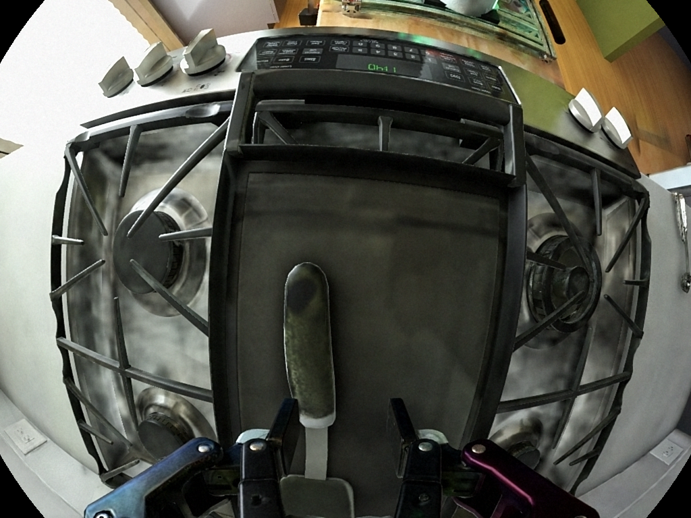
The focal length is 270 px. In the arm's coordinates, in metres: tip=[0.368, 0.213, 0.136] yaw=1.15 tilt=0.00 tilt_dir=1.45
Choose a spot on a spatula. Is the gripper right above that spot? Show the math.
Spatula: at (311, 321)
Spot straight below the gripper: (342, 370)
Gap right in the image ≈ -0.018 m
Gap up in the image ≈ 0.040 m
Image right, in the arm's axes = (cos(yaw), sin(yaw)) = (cos(1.15), sin(1.15)) = (0.408, 0.913)
Image up, in the arm's axes = (-sin(yaw), cos(yaw)) = (-0.913, 0.408)
Move = gap right × image right + gap up × image up = -0.018 × (0.408, 0.913) + 0.040 × (-0.913, 0.408) = (-0.044, 0.000) m
Target = tip + move = (0.368, 0.213) + (-0.044, 0.000) = (0.324, 0.213) m
Length of the move = √((-0.044)² + 0.000²) = 0.044 m
Lined up (within 0.02 m)? 0.044 ≥ 0.02, so no
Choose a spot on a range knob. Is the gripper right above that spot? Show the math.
Range knob: at (115, 85)
Spot straight below the gripper: (342, 370)
Gap right in the image ≈ -0.275 m
Gap up in the image ≈ 0.286 m
Image right, in the arm's axes = (cos(yaw), sin(yaw)) = (cos(1.15), sin(1.15)) = (0.408, 0.913)
Image up, in the arm's axes = (-sin(yaw), cos(yaw)) = (-0.913, 0.408)
Move = gap right × image right + gap up × image up = -0.275 × (0.408, 0.913) + 0.286 × (-0.913, 0.408) = (-0.373, -0.134) m
Target = tip + move = (0.368, 0.213) + (-0.373, -0.134) = (-0.005, 0.079) m
Length of the move = √((-0.373)² + (-0.134)²) = 0.396 m
Lined up (within 0.02 m)? 0.396 ≥ 0.02, so no
